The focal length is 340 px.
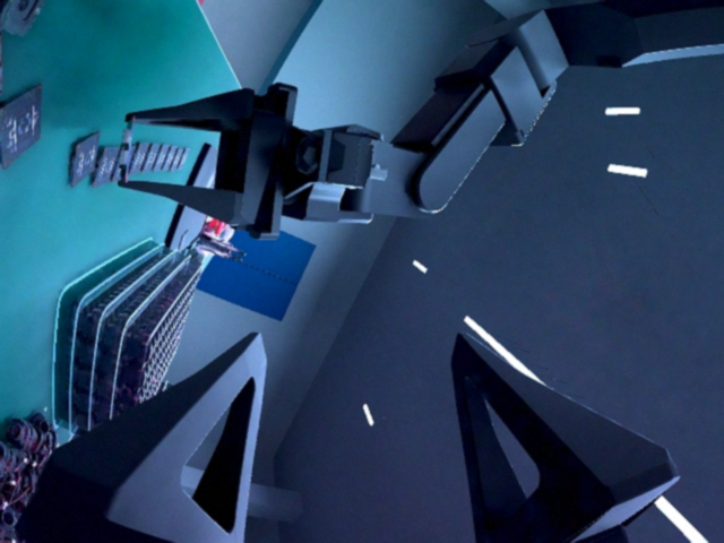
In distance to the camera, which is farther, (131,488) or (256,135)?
(256,135)

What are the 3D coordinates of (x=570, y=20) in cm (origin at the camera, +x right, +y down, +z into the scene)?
(24.6, -29.5, 27.4)

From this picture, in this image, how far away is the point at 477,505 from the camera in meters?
0.08

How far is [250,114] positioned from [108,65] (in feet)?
0.45

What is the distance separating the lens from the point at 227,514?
0.07 m

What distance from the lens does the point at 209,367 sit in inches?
3.05

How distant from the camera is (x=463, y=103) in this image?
28.7cm

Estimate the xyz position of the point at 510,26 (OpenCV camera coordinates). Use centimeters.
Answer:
(17.8, -29.3, 30.9)

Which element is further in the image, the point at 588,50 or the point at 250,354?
the point at 588,50

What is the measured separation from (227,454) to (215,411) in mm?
26

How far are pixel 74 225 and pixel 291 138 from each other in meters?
0.22

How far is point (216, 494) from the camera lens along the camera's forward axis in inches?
2.99

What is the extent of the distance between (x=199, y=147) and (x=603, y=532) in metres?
0.70

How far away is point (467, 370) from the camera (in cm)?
9.5

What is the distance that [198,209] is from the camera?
181 millimetres

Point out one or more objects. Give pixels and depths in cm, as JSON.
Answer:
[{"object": "dark circuit board", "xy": [127, 139], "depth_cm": 14.7}]

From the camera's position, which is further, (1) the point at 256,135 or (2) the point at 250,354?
(1) the point at 256,135

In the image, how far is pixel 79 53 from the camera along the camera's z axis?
0.13 m
